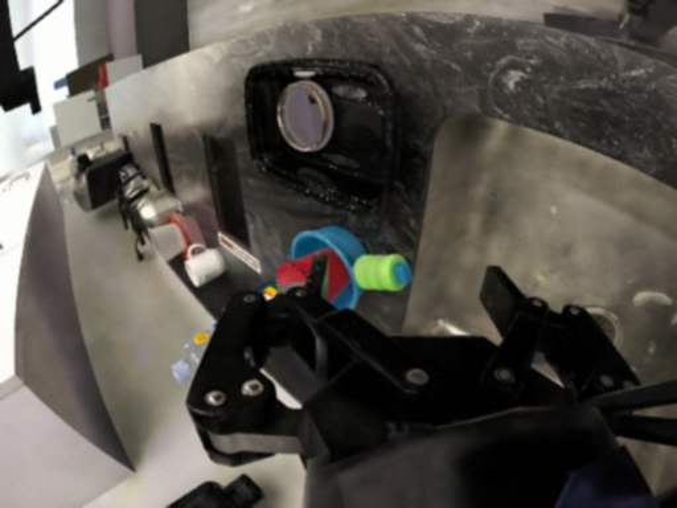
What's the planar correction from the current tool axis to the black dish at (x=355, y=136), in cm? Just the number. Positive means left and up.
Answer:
(+3.1, +6.4)
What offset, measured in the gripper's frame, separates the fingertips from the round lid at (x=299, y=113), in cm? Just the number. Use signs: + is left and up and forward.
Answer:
(+9.9, +9.3, +23.2)
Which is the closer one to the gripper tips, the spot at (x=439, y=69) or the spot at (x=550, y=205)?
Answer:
spot at (x=439, y=69)
